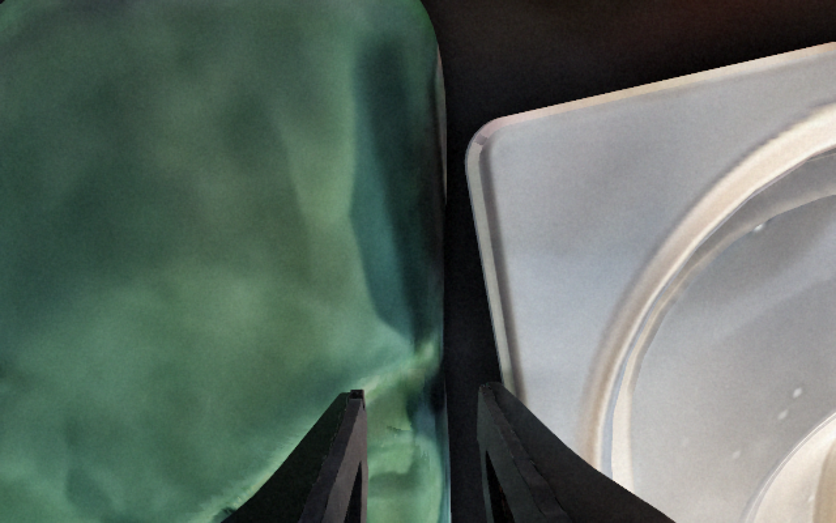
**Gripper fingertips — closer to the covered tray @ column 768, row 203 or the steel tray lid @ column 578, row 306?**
The steel tray lid

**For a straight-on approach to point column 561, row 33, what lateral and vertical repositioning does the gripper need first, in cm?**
Right by 3.6 centimeters; up by 7.4 centimeters

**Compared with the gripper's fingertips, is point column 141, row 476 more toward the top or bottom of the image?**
Bottom

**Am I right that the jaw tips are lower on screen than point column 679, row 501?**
No

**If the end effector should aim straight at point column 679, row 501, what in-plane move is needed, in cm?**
Right by 8.1 centimeters; down by 5.5 centimeters

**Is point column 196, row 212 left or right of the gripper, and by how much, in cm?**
Left by 5.1 centimeters

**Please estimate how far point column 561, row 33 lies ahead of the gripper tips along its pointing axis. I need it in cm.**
4.8 centimeters

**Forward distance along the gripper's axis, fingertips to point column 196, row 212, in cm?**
2.5 centimeters

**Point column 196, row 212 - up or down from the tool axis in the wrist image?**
Up

